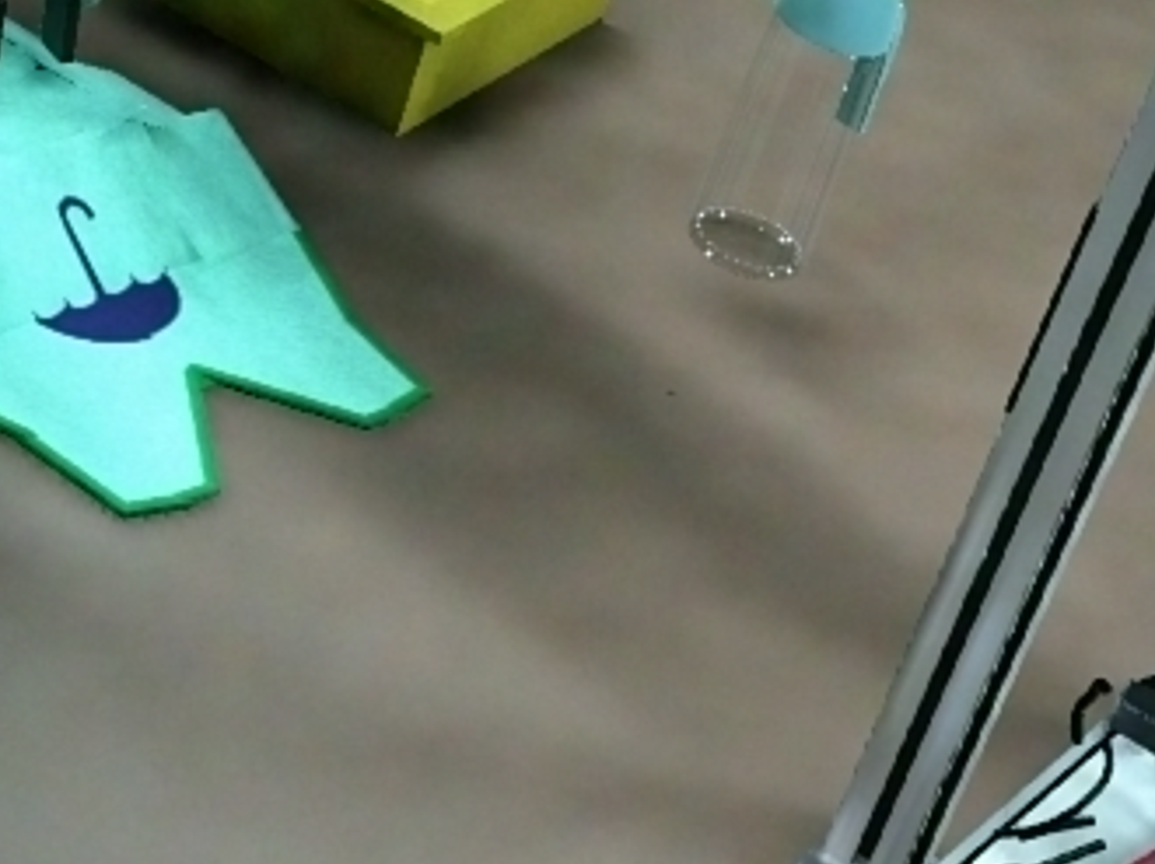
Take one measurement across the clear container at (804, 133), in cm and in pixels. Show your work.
Actual size ≈ 7.2 cm
Edges: (731, 102), (849, 153)
Size in the image = √((849 - 731)² + (153 - 102)²) = 129 px
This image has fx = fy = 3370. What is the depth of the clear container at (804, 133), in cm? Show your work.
Depth = focal length × actual size / size in the image = 3370 × 7.2 / 129 = 188.1 cm
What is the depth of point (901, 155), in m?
2.11
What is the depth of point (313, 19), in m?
1.89
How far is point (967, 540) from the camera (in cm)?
143.5
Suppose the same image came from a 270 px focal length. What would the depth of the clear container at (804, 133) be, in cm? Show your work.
Depth = focal length × actual size / size in the image = 270 × 7.2 / 129 = 15.1 cm
